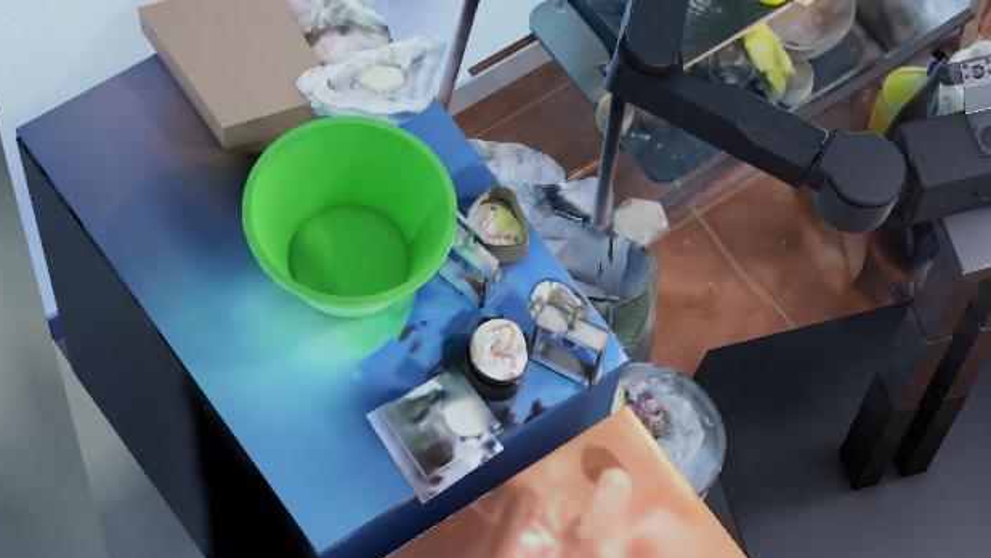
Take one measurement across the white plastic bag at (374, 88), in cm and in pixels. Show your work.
Actual size: about 21.7 cm
Edges: (311, 107), (440, 70)
Apparent size = sqrt((440 - 311)^2 + (107 - 70)^2) = 134 px
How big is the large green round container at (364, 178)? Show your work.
Actual size: about 32.8 cm
Edges: (277, 139), (423, 285)
Apparent size = sqrt((423 - 277)^2 + (285 - 139)^2) = 206 px
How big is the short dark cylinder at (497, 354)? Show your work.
Actual size: about 12.6 cm
Edges: (484, 398), (508, 320)
Apparent size = sqrt((508 - 484)^2 + (398 - 320)^2) = 82 px
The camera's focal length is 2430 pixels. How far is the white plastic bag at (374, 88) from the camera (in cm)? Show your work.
Depth = focal length * actual size / apparent size = 2430 * 21.7 / 134 = 393.5 cm
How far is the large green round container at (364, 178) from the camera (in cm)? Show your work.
Depth = focal length * actual size / apparent size = 2430 * 32.8 / 206 = 386.9 cm
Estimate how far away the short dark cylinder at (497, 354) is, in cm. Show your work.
Depth = focal length * actual size / apparent size = 2430 * 12.6 / 82 = 373.4 cm
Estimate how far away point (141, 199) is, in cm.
383.1
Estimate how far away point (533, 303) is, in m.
3.82
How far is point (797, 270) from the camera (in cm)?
491.8
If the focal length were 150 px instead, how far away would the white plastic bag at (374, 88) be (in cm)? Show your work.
Depth = focal length * actual size / apparent size = 150 * 21.7 / 134 = 24.3 cm
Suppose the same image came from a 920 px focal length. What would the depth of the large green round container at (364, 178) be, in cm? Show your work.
Depth = focal length * actual size / apparent size = 920 * 32.8 / 206 = 146.5 cm
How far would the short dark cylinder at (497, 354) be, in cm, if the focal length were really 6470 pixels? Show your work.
Depth = focal length * actual size / apparent size = 6470 * 12.6 / 82 = 994.2 cm
